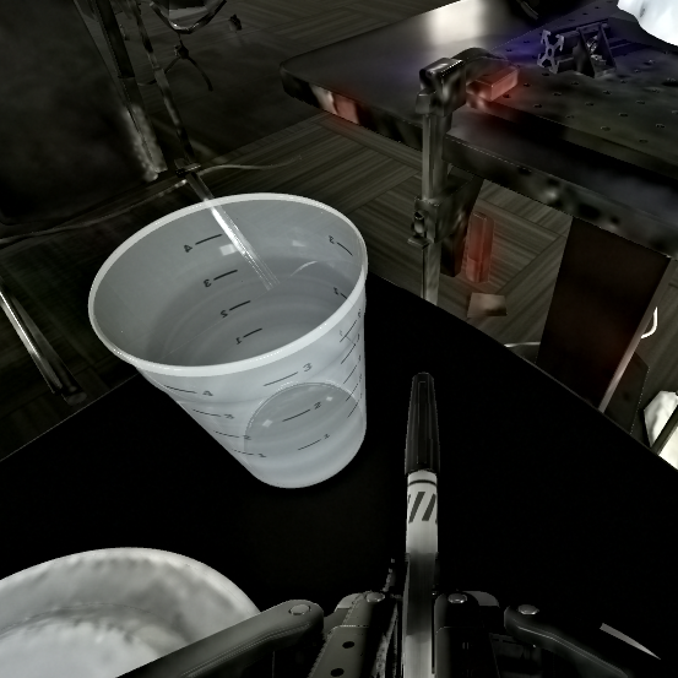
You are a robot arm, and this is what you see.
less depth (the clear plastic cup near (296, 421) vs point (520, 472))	clear plastic cup near (296, 421)
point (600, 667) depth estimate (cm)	8.6
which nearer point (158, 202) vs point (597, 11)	point (597, 11)
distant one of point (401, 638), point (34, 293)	point (34, 293)
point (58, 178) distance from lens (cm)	161.2
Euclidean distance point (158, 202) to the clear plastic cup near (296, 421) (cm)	178.3
